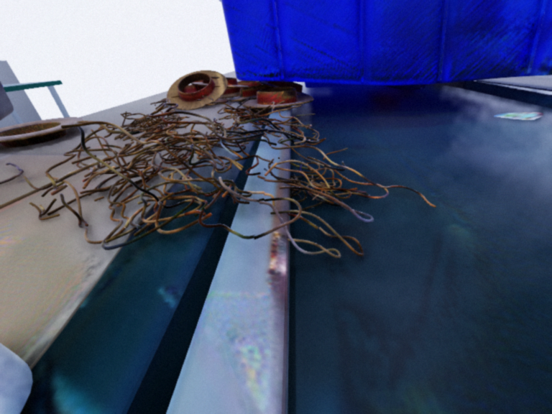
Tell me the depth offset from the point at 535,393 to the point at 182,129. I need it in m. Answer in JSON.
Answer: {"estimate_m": 0.264}
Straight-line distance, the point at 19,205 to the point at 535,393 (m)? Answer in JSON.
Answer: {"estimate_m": 0.314}
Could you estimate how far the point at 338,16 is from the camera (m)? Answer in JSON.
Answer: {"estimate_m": 0.338}
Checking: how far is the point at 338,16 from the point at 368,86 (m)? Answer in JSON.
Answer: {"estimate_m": 0.452}
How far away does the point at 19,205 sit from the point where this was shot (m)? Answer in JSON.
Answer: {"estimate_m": 0.180}
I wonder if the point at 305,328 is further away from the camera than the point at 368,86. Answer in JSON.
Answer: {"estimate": false}
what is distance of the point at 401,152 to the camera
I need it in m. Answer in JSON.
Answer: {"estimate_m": 0.273}
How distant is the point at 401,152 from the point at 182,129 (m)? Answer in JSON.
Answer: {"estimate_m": 0.301}
